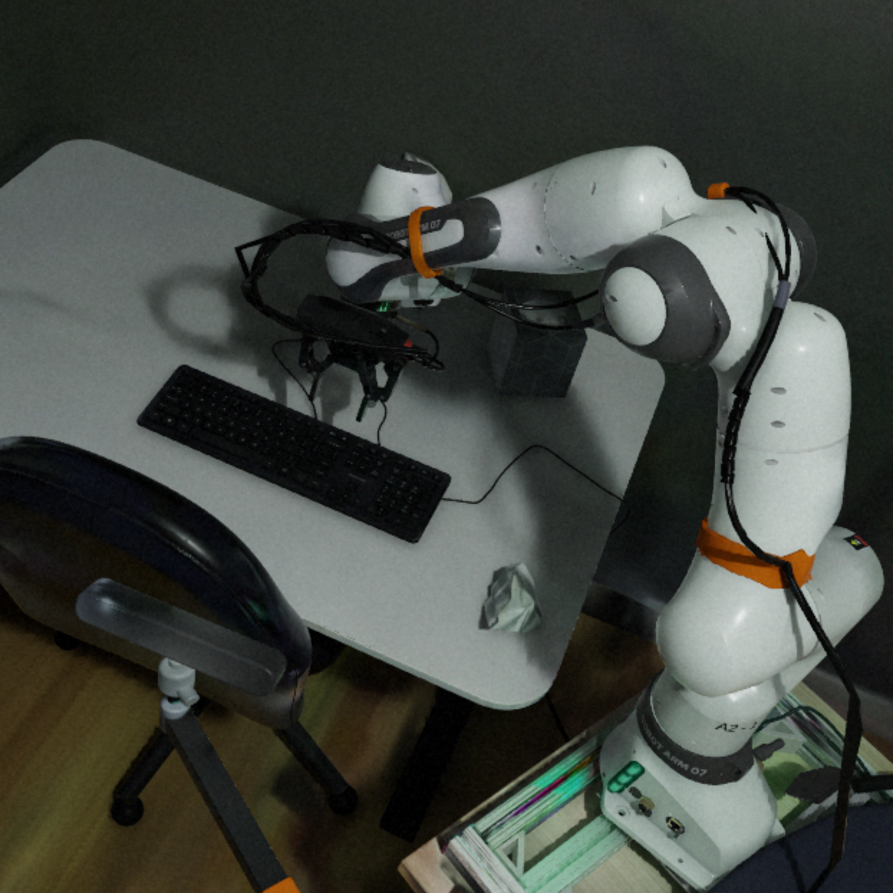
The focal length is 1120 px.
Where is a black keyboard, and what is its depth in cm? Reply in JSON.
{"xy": [283, 458], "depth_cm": 163.3}
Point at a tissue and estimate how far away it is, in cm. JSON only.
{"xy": [503, 609], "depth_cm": 144.3}
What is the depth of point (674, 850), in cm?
125.0
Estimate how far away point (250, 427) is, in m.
1.663
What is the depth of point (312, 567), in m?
1.528
